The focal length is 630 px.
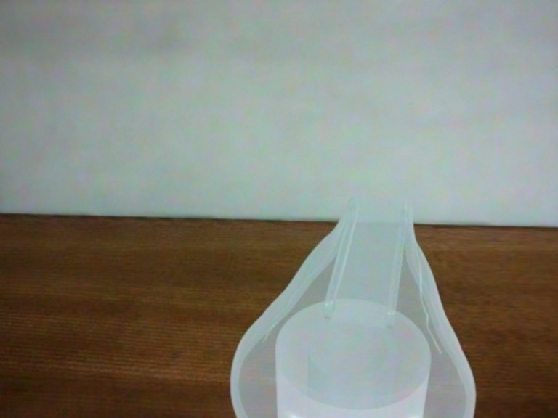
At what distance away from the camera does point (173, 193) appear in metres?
0.422

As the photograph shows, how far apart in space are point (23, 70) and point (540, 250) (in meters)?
0.337

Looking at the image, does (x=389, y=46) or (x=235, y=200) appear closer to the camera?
(x=389, y=46)

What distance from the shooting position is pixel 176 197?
42.3cm

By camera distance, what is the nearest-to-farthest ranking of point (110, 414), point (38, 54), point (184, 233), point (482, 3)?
1. point (110, 414)
2. point (482, 3)
3. point (38, 54)
4. point (184, 233)

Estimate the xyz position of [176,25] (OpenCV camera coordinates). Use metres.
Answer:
(-0.059, -0.106, 0.362)

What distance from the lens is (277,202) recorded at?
16.50 inches

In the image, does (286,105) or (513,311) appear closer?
(513,311)

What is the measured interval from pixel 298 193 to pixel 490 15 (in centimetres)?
15.7

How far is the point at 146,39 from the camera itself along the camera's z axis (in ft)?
1.207

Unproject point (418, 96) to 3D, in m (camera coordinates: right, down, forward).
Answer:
(0.083, -0.067, 0.373)

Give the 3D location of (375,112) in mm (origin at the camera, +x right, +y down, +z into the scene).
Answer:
(58, -58, 381)

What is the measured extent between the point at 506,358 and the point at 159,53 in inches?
10.05

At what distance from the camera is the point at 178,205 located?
0.427m

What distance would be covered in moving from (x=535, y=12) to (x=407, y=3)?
0.228 feet

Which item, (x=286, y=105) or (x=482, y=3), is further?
(x=286, y=105)

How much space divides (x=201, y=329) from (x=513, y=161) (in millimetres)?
216

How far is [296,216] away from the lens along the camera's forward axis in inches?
16.69

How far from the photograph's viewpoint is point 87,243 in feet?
1.336

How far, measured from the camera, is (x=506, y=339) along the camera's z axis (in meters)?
0.325

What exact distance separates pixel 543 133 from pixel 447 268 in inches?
3.95

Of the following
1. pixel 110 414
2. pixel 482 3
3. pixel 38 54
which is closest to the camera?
pixel 110 414

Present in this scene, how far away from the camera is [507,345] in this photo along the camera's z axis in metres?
0.321
